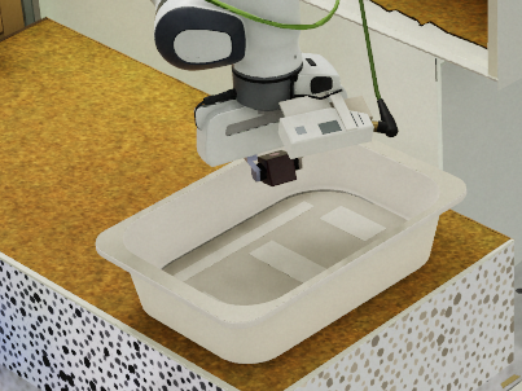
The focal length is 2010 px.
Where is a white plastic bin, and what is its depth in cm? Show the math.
Location: (214, 266)
Edges: (149, 315), (429, 164)
Apparent span = √((429 − 149)² + (315 − 164)²) = 318 px
True span ≈ 41.7 cm
Depth = focal length × true span ÷ apparent span = 2010 × 41.7 ÷ 318 = 263.6 cm
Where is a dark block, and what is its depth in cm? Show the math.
Location: (284, 170)
Edges: (273, 151), (280, 184)
Apparent span = √((280 − 273)² + (184 − 151)²) = 34 px
True span ≈ 4.5 cm
Depth = focal length × true span ÷ apparent span = 2010 × 4.5 ÷ 34 = 266.0 cm
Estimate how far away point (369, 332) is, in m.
2.48
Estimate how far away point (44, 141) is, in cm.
292.8
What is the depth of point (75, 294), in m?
2.59
